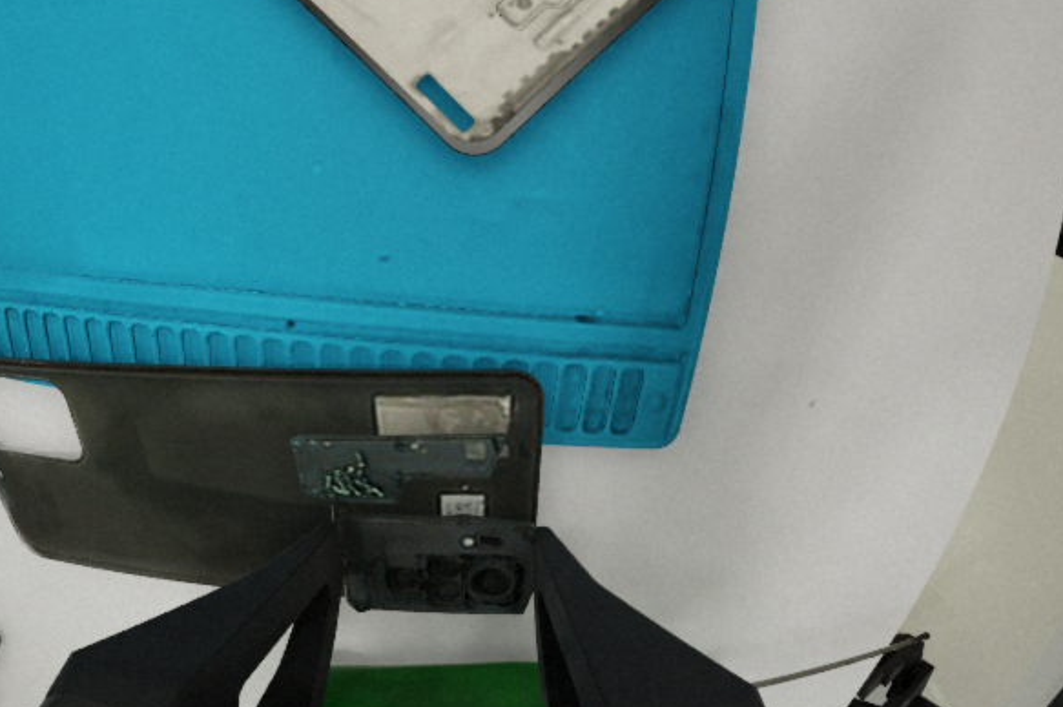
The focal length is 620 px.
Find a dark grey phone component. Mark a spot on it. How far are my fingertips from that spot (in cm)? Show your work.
Where the fingertips would meet: at (436, 547), depth ~ 13.4 cm
Dark grey phone component: at (371, 460), depth ~ 13.0 cm
Ahead = object depth - fingertip depth = 13.0 - 13.4 = -0.4 cm
Right of the fingertips ~ -1.4 cm
Down from the fingertips ~ -2.2 cm
Straight-line distance = sqrt(ahead**2 + right**2 + down**2) = sqrt((-0.4)**2 + (-1.4)**2 + (-2.2)**2) = 2.6 cm
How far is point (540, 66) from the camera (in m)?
0.107
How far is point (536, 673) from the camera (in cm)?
15.5
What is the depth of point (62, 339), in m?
0.123
